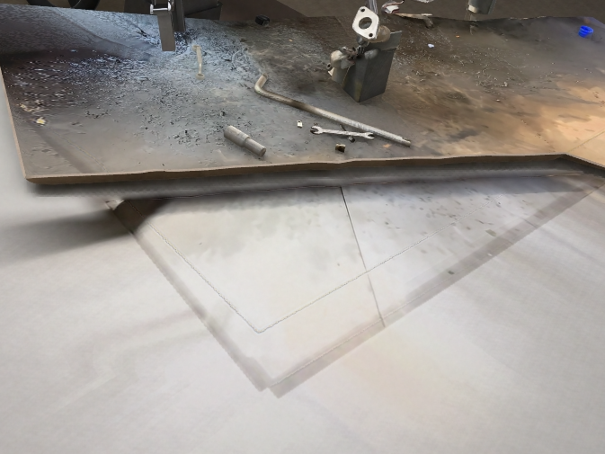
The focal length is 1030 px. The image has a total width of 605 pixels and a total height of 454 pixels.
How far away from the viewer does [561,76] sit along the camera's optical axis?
2.18m

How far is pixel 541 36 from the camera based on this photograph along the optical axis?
91.42 inches

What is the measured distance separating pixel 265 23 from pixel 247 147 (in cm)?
50.6

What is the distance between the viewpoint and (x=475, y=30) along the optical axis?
228.0 centimetres

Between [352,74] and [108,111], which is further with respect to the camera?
[352,74]

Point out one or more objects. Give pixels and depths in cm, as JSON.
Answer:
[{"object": "silver socket", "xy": [233, 137], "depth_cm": 165.6}]

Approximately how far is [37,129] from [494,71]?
3.261 feet

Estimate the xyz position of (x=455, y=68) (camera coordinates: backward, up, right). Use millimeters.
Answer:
(-2099, 324, 313)

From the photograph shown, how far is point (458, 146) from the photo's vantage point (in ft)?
5.99

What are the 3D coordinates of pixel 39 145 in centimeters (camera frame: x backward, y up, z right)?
(-154.3, 12.3, -39.5)

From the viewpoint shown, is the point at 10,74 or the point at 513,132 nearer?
the point at 10,74

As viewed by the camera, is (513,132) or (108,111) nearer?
(108,111)

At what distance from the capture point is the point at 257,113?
5.801ft

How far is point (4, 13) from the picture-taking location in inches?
73.73

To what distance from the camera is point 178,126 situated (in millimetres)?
1677

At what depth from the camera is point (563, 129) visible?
6.478 ft

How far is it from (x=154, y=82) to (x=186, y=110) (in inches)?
3.93

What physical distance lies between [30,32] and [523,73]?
39.53 inches
